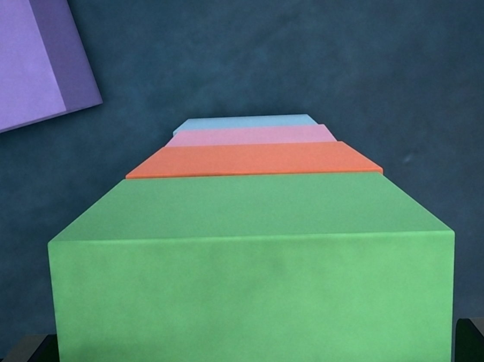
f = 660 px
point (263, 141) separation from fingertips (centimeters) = 12.9
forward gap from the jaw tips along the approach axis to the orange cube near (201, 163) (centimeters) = 5.8
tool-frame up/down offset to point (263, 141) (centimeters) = 3.4 up
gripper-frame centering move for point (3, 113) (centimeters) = 12.0 left, 4.1 up
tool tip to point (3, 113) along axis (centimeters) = 17.4
